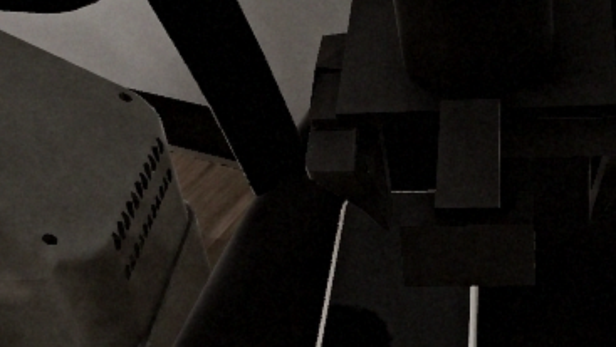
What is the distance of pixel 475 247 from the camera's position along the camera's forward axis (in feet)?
1.087

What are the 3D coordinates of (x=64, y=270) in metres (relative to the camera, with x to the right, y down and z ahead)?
(-0.172, 0.069, 0.764)

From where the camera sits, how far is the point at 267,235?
2.030ft

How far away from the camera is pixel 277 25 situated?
1252 mm

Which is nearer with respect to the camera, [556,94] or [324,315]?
[556,94]

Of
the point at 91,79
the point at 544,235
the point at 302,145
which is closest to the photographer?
the point at 544,235

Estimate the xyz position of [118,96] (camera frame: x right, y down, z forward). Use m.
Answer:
(-0.158, -0.065, 0.902)

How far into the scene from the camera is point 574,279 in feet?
1.797

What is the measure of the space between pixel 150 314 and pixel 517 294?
15.59 inches

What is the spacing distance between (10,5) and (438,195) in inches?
7.44

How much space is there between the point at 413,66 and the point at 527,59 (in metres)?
0.042

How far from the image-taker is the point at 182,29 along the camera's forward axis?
0.571m

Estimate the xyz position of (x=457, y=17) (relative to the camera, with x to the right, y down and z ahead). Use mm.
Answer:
(50, -52, 352)

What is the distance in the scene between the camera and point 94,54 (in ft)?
4.819

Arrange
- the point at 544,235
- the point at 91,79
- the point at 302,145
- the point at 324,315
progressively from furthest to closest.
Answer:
the point at 91,79 → the point at 302,145 → the point at 544,235 → the point at 324,315

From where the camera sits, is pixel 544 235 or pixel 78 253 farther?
pixel 78 253

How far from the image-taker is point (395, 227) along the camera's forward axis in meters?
0.586

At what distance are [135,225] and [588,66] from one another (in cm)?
51.6

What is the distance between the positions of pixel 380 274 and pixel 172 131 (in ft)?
3.125

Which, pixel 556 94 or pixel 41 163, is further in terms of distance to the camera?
pixel 41 163

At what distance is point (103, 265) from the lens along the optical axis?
0.784 m

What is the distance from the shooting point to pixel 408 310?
533mm

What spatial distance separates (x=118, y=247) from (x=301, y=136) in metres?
0.190
